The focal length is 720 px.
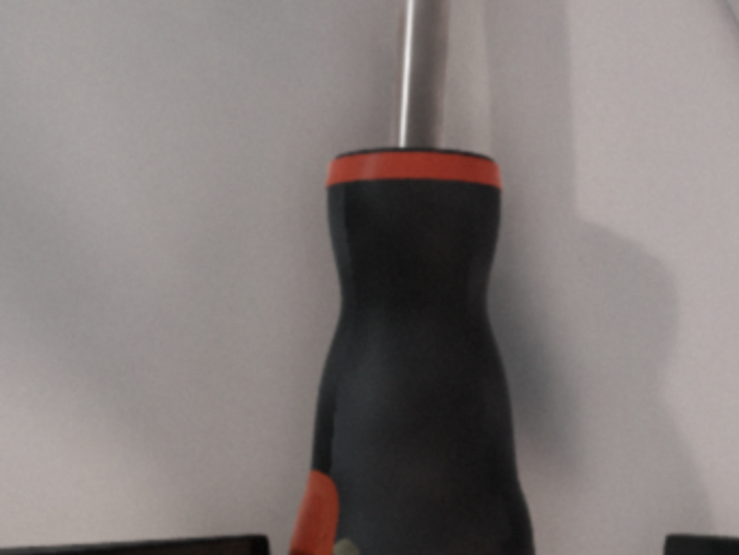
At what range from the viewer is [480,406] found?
7.3 centimetres

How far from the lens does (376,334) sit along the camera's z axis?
0.074 meters

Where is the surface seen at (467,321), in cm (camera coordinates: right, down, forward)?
(1.1, 0.5, 7.5)

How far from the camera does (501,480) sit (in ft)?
0.242

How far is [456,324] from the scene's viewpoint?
0.074 m

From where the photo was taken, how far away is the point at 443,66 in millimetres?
80

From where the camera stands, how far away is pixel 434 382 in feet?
0.234

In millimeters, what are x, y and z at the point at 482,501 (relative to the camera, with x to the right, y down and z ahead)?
(12, 23, 71)

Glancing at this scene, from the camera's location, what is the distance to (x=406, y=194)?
2.85 inches

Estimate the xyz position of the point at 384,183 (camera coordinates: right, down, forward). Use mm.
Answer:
(2, -9, 73)

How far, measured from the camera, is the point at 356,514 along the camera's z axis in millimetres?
71

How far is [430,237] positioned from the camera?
0.073m
